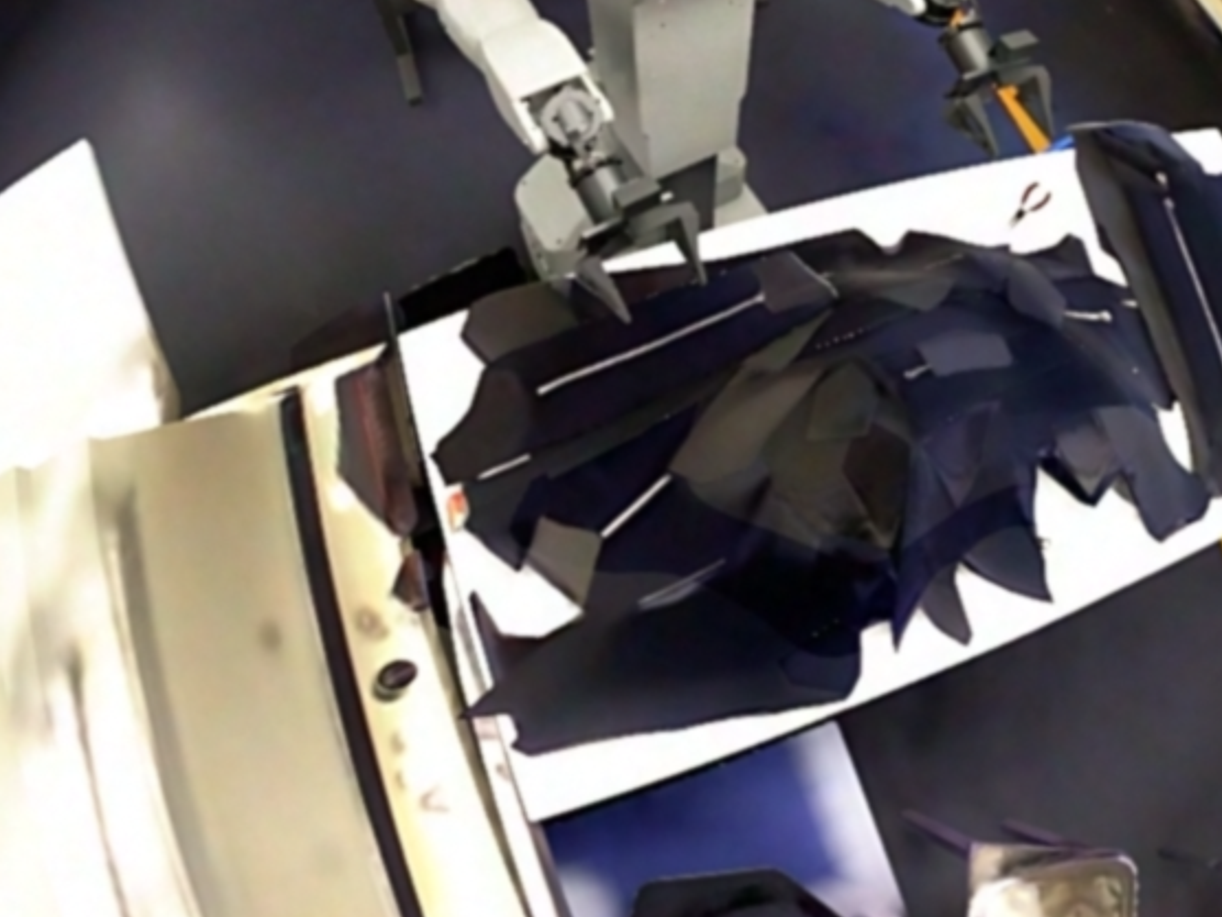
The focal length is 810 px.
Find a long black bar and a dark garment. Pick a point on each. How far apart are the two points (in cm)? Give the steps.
Long black bar: at (293, 410), depth ≈ 101.9 cm
Dark garment: at (713, 322), depth ≈ 94.3 cm
Gap in the image plane ≈ 58.9 cm
Depth gap = 101.9 - 94.3 = 7.6 cm
Total distance = √(gap in the image plane² + depth gap²) = √(58.9² + 7.6²) = 59.4 cm
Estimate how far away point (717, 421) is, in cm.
87.0
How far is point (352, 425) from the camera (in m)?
1.028
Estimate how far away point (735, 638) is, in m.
0.885
